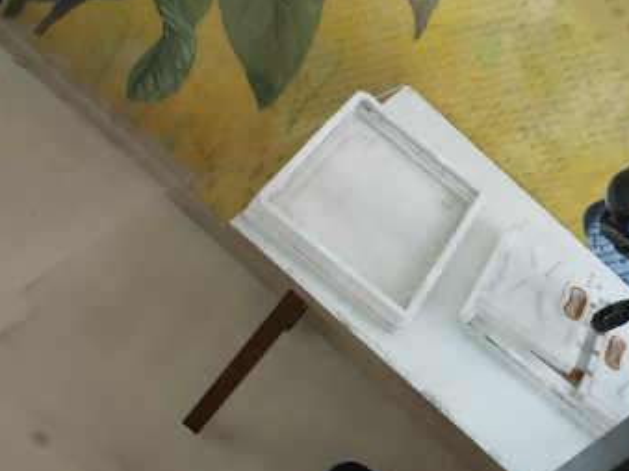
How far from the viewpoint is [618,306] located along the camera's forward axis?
199.6cm

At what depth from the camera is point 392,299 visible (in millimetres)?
1919

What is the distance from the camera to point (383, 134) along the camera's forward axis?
2.215m

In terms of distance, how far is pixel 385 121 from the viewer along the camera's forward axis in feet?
7.287

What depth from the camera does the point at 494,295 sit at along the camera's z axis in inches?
76.53

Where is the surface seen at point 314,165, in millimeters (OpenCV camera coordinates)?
(1, -134, 2048)

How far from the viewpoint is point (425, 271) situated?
1988mm

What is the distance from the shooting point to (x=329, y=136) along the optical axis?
210.0 centimetres

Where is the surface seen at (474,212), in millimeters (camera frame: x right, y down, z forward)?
(325, -48, 2128)

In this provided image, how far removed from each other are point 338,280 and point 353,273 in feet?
0.103

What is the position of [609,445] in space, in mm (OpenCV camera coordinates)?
(431, 307, 1485)

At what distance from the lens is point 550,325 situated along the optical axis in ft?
6.399

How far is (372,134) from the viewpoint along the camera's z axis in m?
2.208
